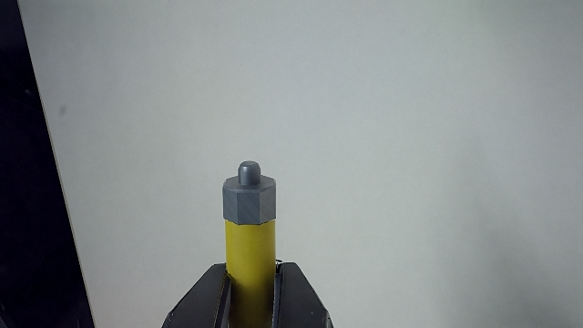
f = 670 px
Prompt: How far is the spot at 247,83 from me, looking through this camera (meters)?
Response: Looks like 0.214 m.

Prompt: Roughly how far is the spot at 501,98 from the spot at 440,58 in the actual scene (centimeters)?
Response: My estimate is 2.0 cm.

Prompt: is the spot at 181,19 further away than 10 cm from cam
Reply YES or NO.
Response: YES.

